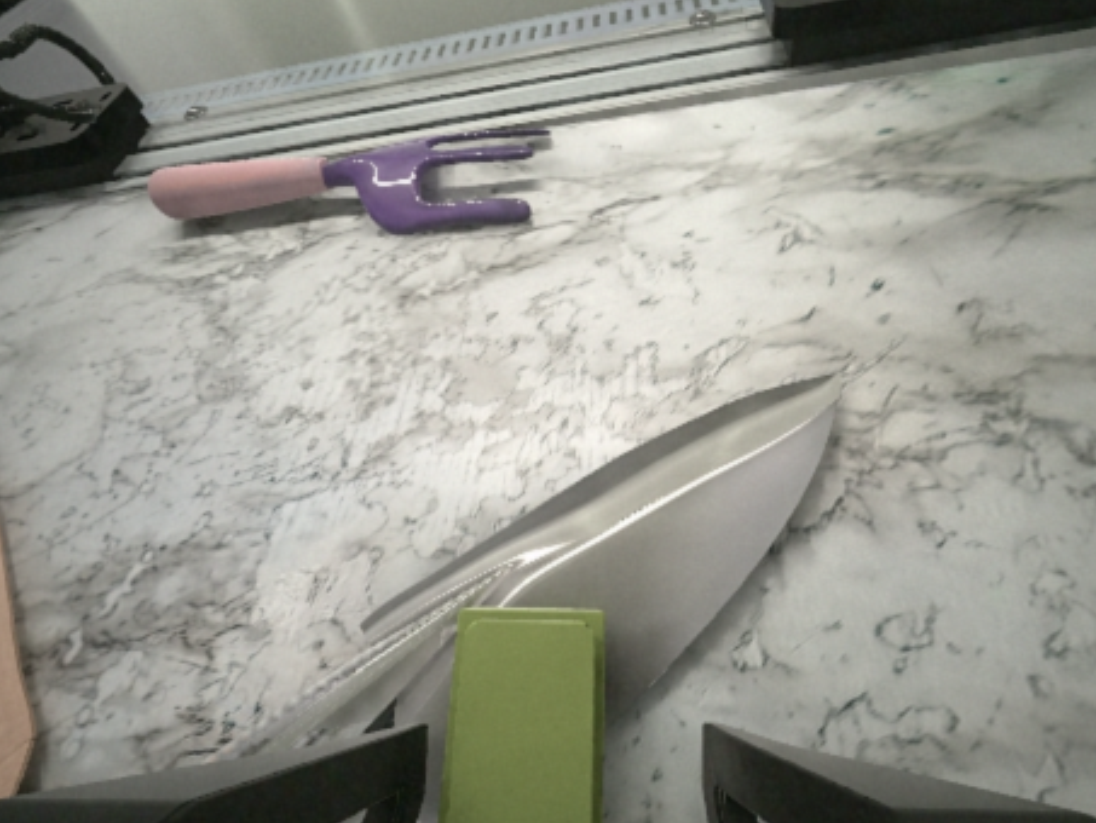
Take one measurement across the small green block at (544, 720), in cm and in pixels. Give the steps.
True span ≈ 3.2 cm
Edges: (447, 720), (604, 720)
Apparent span = 604 - 447 = 157 px
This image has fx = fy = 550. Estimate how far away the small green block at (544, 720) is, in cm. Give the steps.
Distance from the camera = focal length · true span / apparent span = 550 · 3.2 / 157 = 11.2 cm
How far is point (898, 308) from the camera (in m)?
0.192
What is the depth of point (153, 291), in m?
0.278
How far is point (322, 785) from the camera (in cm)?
7.1
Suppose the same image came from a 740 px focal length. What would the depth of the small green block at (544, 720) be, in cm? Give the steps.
Distance from the camera = focal length · true span / apparent span = 740 · 3.2 / 157 = 15.1 cm
